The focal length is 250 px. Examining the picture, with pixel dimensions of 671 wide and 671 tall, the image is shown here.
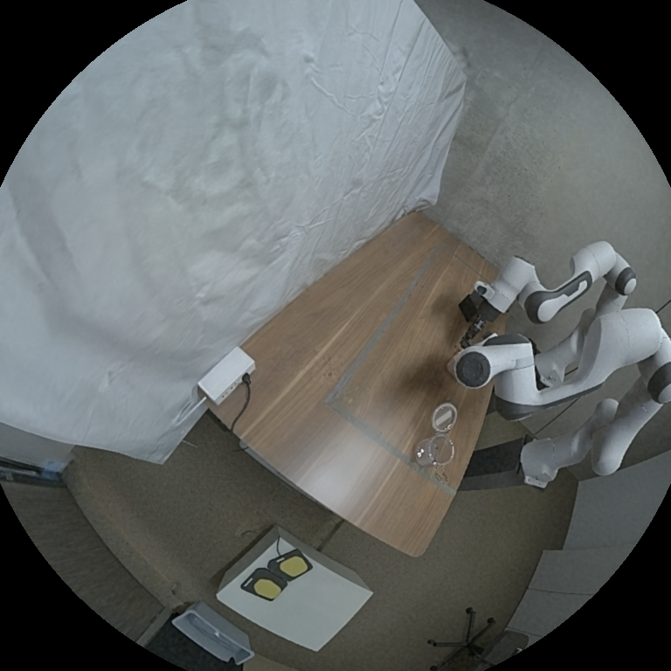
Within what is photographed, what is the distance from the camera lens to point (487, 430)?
5.547 ft

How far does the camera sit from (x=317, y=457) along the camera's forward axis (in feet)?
1.805

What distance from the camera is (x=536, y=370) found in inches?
35.49

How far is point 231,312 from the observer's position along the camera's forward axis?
1.522ft

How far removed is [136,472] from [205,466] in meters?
0.454

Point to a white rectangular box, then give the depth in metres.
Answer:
[301, 585], 0.708 metres

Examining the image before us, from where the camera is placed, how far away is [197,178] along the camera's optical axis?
0.211m

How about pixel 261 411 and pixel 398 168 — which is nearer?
pixel 261 411

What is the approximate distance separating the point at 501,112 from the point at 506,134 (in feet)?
0.397

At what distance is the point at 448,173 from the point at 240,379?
4.648 ft

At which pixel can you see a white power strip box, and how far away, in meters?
[238, 372], 0.560 meters

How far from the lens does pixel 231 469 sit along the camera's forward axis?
3.851 feet

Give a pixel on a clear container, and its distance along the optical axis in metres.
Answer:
(442, 417), 0.597 metres

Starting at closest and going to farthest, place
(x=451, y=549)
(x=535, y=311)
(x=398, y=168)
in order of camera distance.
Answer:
1. (x=535, y=311)
2. (x=398, y=168)
3. (x=451, y=549)

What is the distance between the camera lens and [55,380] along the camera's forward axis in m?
0.153

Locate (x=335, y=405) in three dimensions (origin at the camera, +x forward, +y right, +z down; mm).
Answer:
(630, 1, 180)

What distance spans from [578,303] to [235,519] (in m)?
2.308

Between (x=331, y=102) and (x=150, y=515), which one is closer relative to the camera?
(x=331, y=102)

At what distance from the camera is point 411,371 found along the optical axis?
29.17 inches

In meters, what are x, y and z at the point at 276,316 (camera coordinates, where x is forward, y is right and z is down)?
(0.722, -0.172, -0.055)
